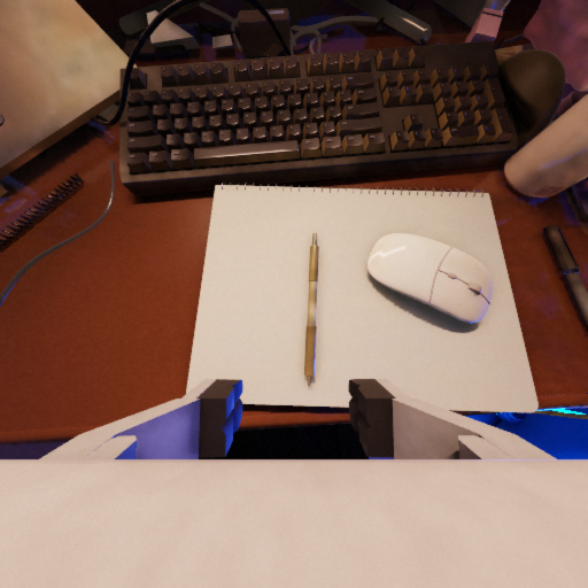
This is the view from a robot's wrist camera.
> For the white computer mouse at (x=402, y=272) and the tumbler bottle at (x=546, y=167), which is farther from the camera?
It's the tumbler bottle.
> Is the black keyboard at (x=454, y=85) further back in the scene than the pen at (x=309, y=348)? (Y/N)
Y
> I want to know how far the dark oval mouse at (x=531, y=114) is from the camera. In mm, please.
Its depth is about 186 millimeters.
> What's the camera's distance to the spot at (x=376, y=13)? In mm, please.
282 millimeters.
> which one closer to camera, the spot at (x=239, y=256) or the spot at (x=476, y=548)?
The spot at (x=476, y=548), I think.
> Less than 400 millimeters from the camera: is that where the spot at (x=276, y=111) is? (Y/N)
Y
